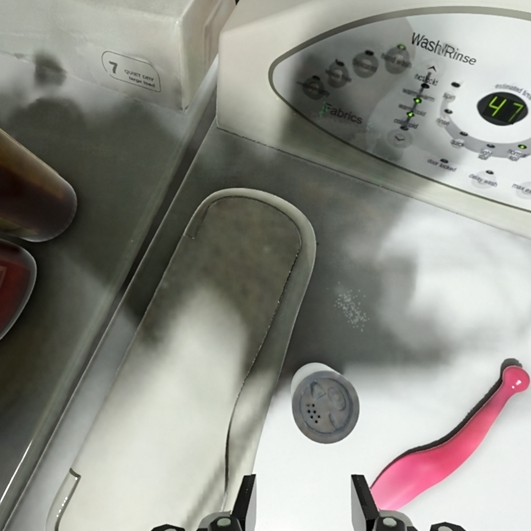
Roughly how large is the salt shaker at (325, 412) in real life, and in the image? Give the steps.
Real size ≈ 5.2 cm
Endpoints: (325, 364), (325, 444)
Apparent size = 444 - 364 = 80 px
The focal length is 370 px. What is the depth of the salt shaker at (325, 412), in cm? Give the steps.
Distance from the camera = focal length × real size / apparent size = 370 × 5.2 / 80 = 24.1 cm
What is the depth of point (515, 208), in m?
0.32
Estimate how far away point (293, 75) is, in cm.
30.7
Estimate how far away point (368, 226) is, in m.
0.35
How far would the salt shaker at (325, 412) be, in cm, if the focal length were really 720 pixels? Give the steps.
Distance from the camera = focal length × real size / apparent size = 720 × 5.2 / 80 = 46.8 cm
